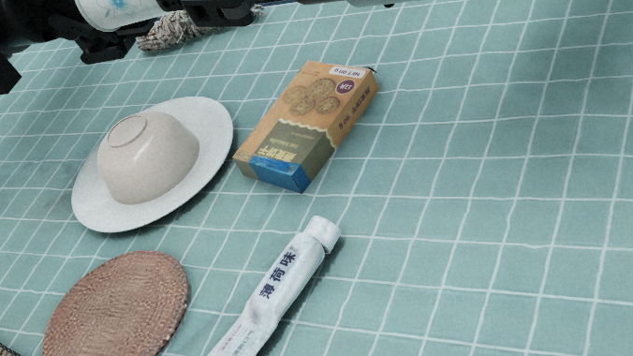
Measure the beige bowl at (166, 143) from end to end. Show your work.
True span ≈ 10.9 cm
Edge pixels: (108, 191), (179, 120)
Span in pixels = √((179 - 108)² + (191 - 120)²) = 100 px
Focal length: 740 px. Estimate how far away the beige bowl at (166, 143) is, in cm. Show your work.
Depth = focal length × true span / span in pixels = 740 × 10.9 / 100 = 80.7 cm
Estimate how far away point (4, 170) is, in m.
0.962
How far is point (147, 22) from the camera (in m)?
0.671
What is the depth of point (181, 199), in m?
0.759
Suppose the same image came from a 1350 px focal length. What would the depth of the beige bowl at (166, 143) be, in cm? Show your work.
Depth = focal length × true span / span in pixels = 1350 × 10.9 / 100 = 147.2 cm
